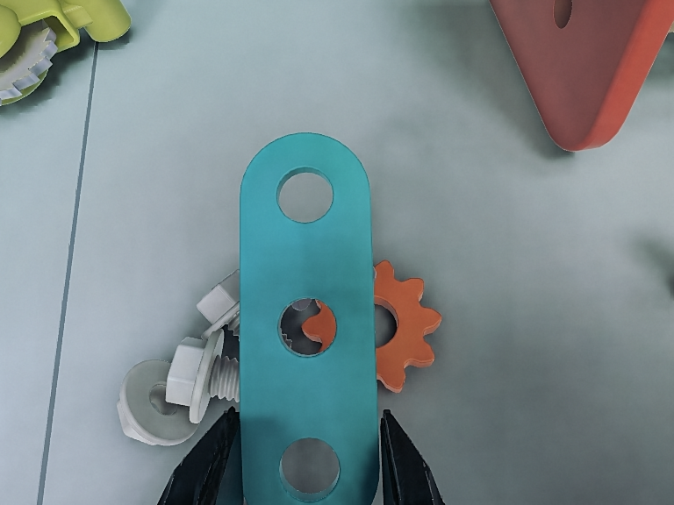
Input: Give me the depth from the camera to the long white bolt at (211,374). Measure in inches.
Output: 6.3 in
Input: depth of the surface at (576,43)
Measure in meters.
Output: 0.186 m
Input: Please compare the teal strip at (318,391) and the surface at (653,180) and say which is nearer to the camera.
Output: the teal strip at (318,391)
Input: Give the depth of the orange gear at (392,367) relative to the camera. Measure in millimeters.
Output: 171 mm
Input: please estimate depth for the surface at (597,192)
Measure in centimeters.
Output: 20.7 cm
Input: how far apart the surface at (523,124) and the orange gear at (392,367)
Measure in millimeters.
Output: 142 mm
